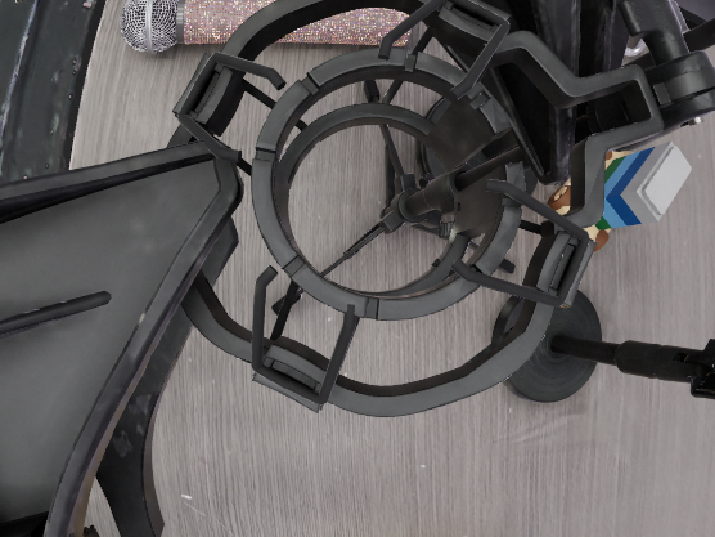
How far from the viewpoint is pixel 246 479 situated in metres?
0.374

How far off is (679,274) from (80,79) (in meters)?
0.601

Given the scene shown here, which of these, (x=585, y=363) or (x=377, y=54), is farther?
(x=585, y=363)

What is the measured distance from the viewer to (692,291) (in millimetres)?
468

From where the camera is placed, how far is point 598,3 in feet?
0.409

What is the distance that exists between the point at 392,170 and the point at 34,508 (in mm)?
325

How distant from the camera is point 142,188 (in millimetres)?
91

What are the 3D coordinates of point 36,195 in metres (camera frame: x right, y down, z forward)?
(-0.058, -0.011, 0.078)

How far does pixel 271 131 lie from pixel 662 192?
34.6cm

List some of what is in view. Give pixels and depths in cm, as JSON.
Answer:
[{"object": "short black microphone stand", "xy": [706, 371], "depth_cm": 24.3}, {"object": "black tripod stand", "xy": [639, 116], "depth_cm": 10.4}]

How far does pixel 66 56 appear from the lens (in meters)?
0.345

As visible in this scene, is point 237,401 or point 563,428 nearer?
point 237,401

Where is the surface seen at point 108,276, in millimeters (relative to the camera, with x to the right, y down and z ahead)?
(-47, 2, 88)

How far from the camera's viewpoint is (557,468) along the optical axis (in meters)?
0.429

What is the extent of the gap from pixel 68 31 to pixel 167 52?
0.307 ft

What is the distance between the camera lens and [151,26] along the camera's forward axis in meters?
0.318

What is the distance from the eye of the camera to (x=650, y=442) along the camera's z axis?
45.3 cm
